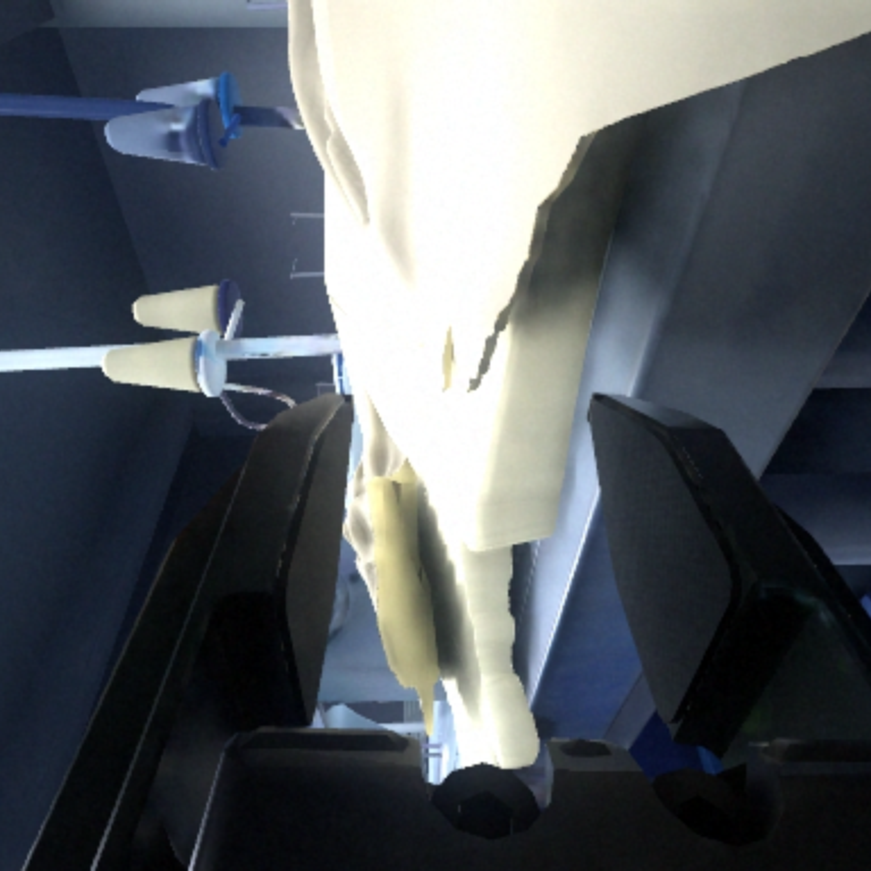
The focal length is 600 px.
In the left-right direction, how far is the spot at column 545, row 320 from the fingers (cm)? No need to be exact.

Approximately 2cm to the right.

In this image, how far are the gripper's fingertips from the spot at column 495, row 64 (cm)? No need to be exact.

Close to 6cm.

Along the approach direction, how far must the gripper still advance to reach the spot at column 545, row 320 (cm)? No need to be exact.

Around 6cm to go.

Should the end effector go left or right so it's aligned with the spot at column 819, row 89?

Easy: right.

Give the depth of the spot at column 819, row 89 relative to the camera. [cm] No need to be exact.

I'd say 9cm.

